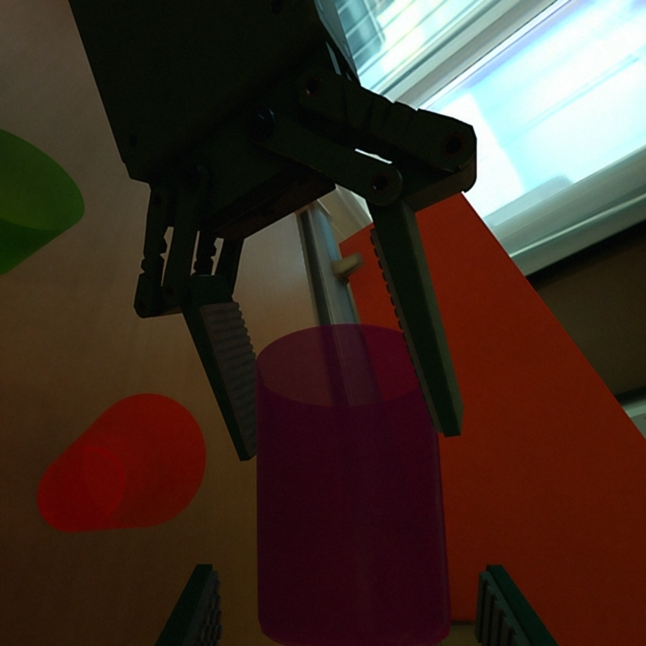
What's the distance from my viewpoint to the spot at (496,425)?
478mm
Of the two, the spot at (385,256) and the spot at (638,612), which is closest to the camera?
the spot at (385,256)
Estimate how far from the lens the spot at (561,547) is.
386mm
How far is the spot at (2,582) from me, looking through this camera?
178mm
